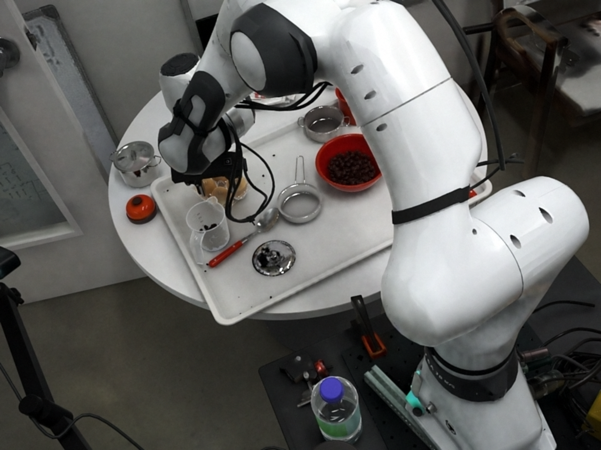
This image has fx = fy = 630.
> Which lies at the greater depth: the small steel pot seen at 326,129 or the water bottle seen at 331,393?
The small steel pot.
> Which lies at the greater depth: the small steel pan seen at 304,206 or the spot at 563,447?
The small steel pan seen at 304,206.
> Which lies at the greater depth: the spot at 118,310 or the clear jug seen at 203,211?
The spot at 118,310.
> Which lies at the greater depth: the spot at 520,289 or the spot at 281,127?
The spot at 281,127.
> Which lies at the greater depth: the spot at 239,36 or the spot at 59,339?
The spot at 59,339.
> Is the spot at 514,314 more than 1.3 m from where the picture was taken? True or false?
False.
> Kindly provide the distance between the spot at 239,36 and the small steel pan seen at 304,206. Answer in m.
Approx. 0.74 m.
